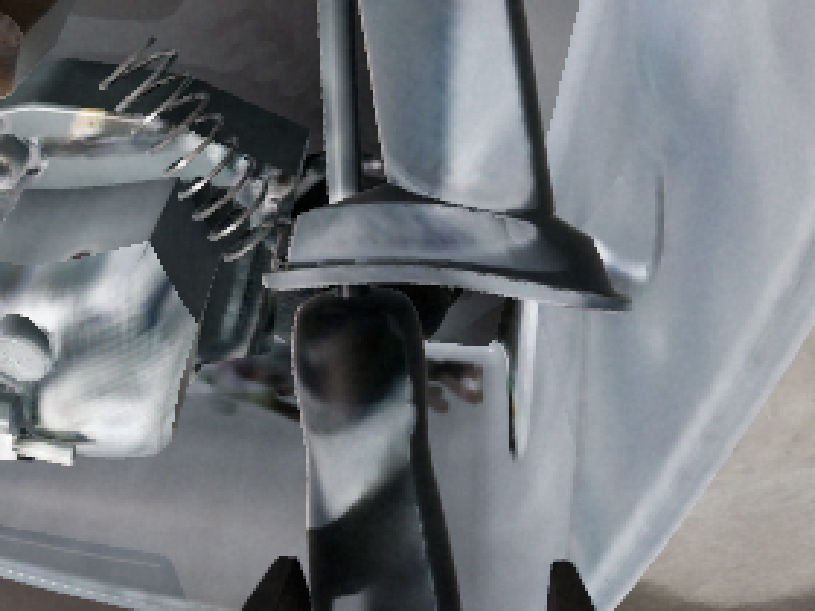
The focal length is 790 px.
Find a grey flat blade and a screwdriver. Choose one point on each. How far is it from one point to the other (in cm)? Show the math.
Grey flat blade: pixel (461, 48), depth ≈ 9.1 cm
Screwdriver: pixel (379, 426), depth ≈ 10.8 cm
Offset in the image plane ≈ 4.9 cm
Depth offset = 10.8 - 9.1 = 1.7 cm
Distance = sqrt(offset in the image plane^2 + depth offset^2) = sqrt(4.9^2 + 1.7^2) = 5.2 cm
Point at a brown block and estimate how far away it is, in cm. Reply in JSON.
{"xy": [10, 1], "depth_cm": 8.6}
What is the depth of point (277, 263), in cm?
13.6
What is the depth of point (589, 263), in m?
0.099
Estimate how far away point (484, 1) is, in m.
0.091
